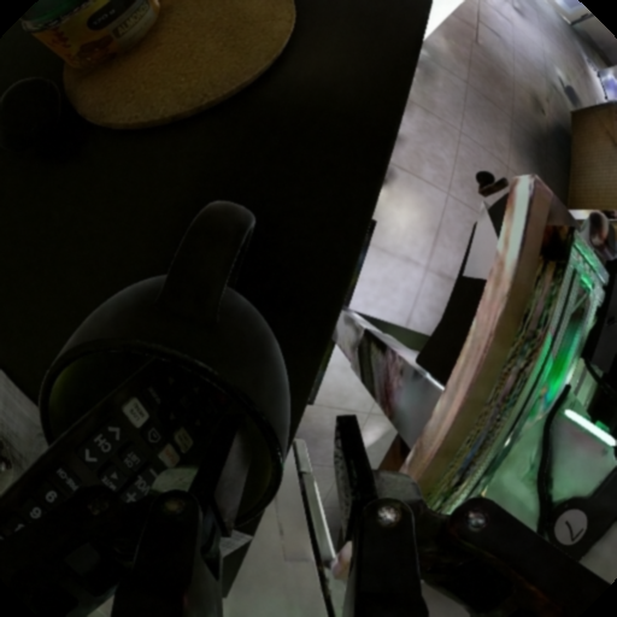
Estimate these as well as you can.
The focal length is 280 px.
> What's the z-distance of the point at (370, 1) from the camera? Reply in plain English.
131 mm, roughly.
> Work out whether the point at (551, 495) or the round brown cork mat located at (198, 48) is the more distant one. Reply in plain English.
The point at (551, 495) is more distant.
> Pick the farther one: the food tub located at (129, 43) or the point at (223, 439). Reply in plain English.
The farther one is the food tub located at (129, 43).
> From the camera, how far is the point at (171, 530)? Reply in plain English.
It's about 39 mm away.
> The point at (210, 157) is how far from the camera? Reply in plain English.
It's 150 mm away.
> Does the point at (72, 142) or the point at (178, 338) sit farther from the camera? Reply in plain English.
The point at (72, 142), it's more distant.
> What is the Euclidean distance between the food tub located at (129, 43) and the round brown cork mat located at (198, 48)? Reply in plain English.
Estimated: 54 mm.
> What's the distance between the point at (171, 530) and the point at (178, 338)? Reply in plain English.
Roughly 48 mm.
